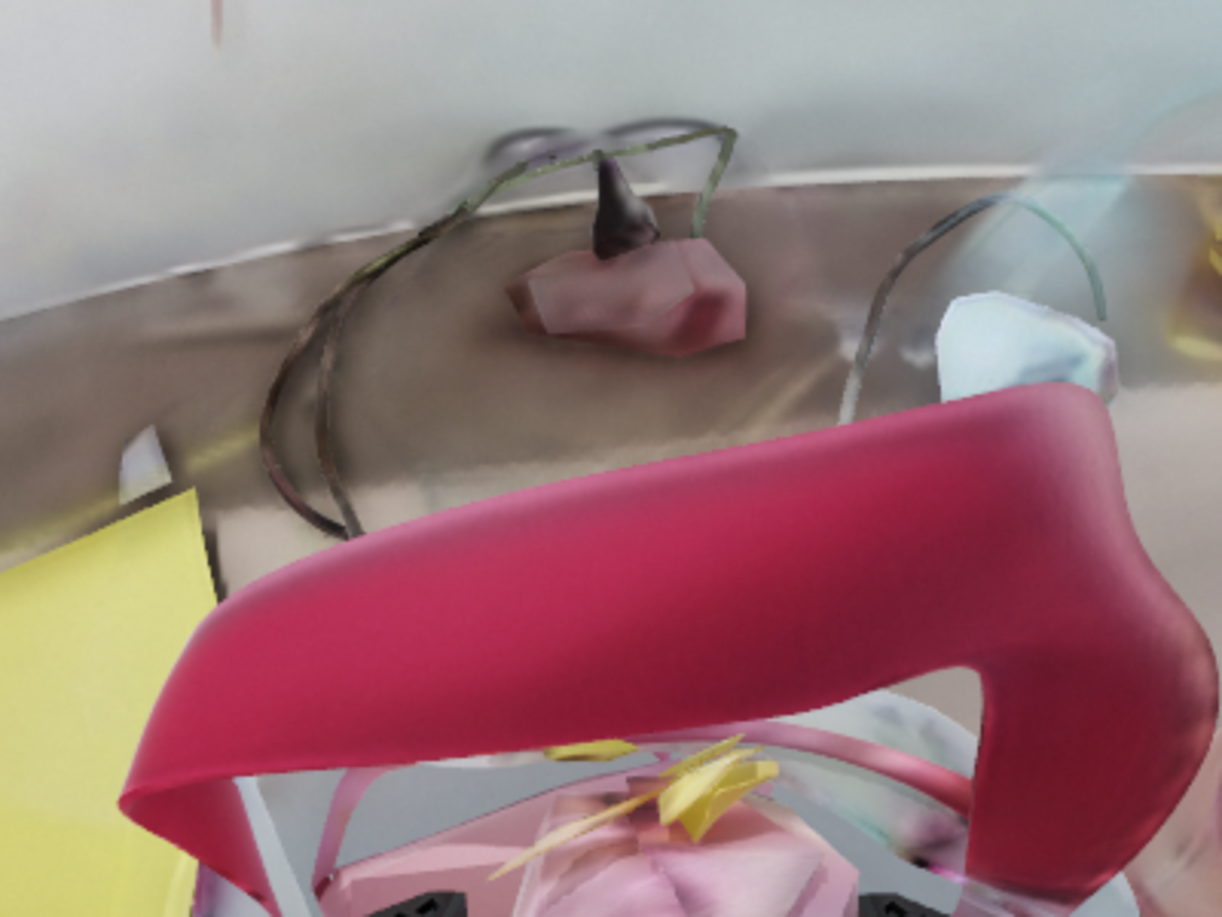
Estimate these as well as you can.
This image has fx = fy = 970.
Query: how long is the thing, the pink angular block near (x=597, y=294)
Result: 10.8 cm
